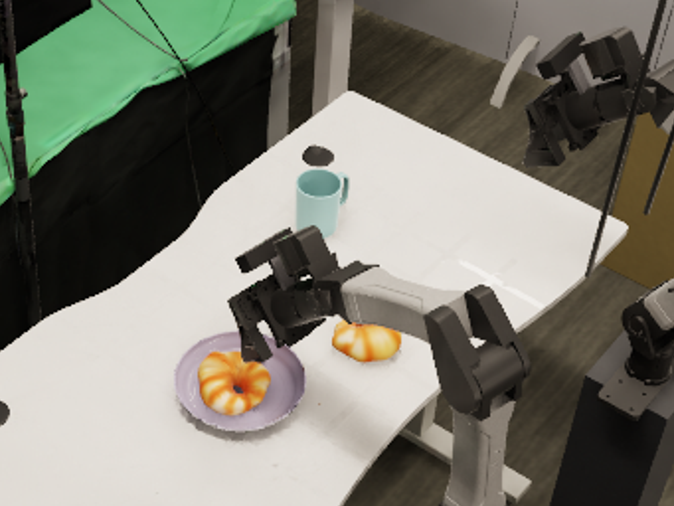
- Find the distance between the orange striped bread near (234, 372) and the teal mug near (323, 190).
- 0.43 m.
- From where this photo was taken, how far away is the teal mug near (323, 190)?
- 2.33 m.
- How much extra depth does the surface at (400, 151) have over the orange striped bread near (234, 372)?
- 0.47 m.
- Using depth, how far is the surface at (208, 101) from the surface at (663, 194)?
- 1.11 m.
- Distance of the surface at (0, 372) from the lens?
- 2.06 m.
